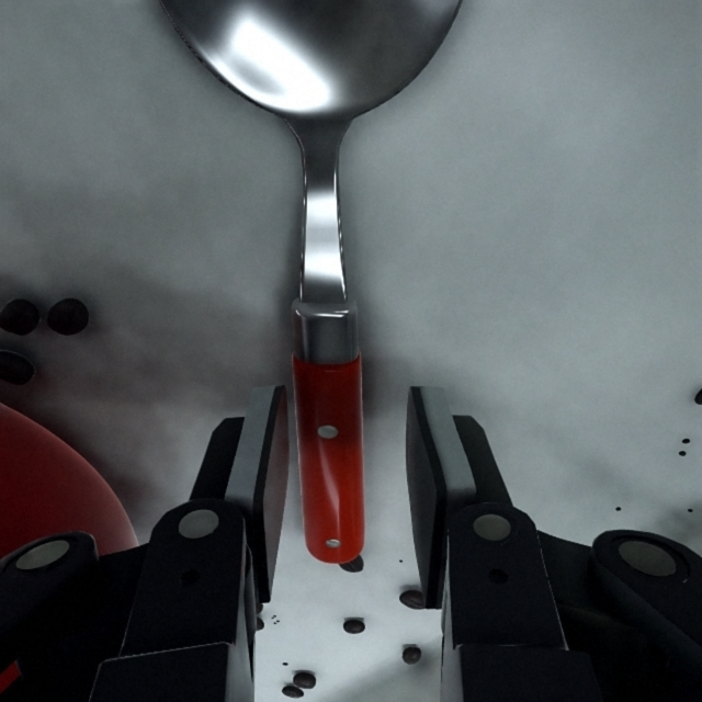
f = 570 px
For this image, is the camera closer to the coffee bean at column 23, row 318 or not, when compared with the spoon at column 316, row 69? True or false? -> False.
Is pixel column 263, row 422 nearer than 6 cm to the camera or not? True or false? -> False.
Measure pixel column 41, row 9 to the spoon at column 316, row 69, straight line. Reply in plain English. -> Best guess: 4.1 cm.
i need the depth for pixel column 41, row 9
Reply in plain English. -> Approximately 8.3 cm.
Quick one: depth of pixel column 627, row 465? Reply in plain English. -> 15.0 cm.
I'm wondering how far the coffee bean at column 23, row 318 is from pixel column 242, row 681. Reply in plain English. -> Roughly 8.8 cm.
